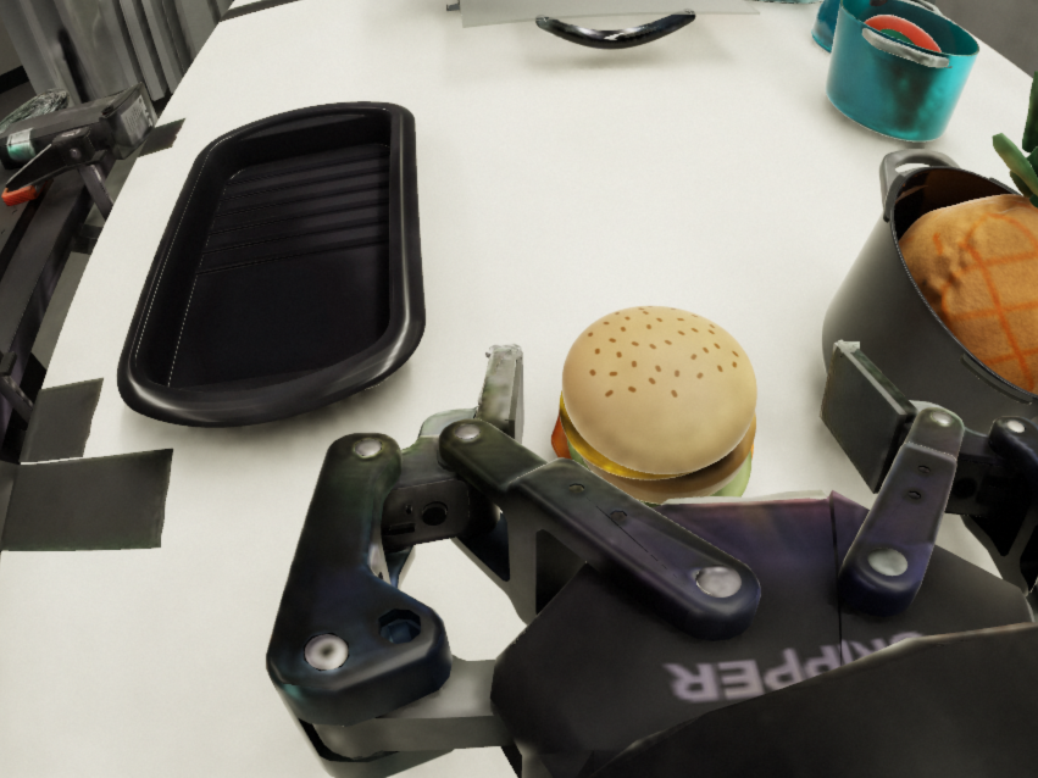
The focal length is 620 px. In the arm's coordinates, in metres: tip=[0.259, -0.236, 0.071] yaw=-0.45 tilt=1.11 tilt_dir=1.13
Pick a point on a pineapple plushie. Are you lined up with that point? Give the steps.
Pineapple plushie: at (999, 307)
Spot straight below the gripper: (667, 393)
Gap right in the picture ≈ 0.123 m
Gap up in the picture ≈ 0.015 m
Picture right, in the arm's axes = (cos(yaw), sin(yaw)) = (cos(-0.45), sin(-0.45)) = (0.900, -0.435)
Picture up, in the arm's axes = (-sin(yaw), cos(yaw)) = (0.435, 0.900)
Move = gap right × picture right + gap up × picture up = 0.123 × (0.900, -0.435) + 0.015 × (0.435, 0.900) = (0.117, -0.040) m
Goal = tip + move = (0.259, -0.236) + (0.117, -0.040) = (0.376, -0.276) m
Distance to move = √(0.117² + (-0.040)²) = 0.124 m
Lined up (within 0.02 m)? 0.124 ≥ 0.02, so no
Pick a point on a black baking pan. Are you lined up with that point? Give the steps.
Black baking pan: at (332, 311)
Spot straight below the gripper: (667, 393)
Gap right in the picture ≈ -0.148 m
Gap up in the picture ≈ 0.094 m
Picture right, in the arm's axes = (cos(yaw), sin(yaw)) = (cos(-0.45), sin(-0.45)) = (0.900, -0.435)
Picture up, in the arm's axes = (-sin(yaw), cos(yaw)) = (0.435, 0.900)
Move = gap right × picture right + gap up × picture up = -0.148 × (0.900, -0.435) + 0.094 × (0.435, 0.900) = (-0.092, 0.149) m
Goal = tip + move = (0.259, -0.236) + (-0.092, 0.149) = (0.167, -0.087) m
Distance to move = √((-0.092)² + 0.149²) = 0.175 m
Lined up (within 0.02 m)? 0.175 ≥ 0.02, so no
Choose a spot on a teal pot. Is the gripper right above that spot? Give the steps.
Teal pot: at (897, 94)
Spot straight below the gripper: (667, 393)
Gap right in the picture ≈ 0.209 m
Gap up in the picture ≈ 0.259 m
Picture right, in the arm's axes = (cos(yaw), sin(yaw)) = (cos(-0.45), sin(-0.45)) = (0.900, -0.435)
Picture up, in the arm's axes = (-sin(yaw), cos(yaw)) = (0.435, 0.900)
Move = gap right × picture right + gap up × picture up = 0.209 × (0.900, -0.435) + 0.259 × (0.435, 0.900) = (0.301, 0.142) m
Goal = tip + move = (0.259, -0.236) + (0.301, 0.142) = (0.560, -0.094) m
Distance to move = √(0.301² + 0.142²) = 0.333 m
Lined up (within 0.02 m)? 0.333 ≥ 0.02, so no
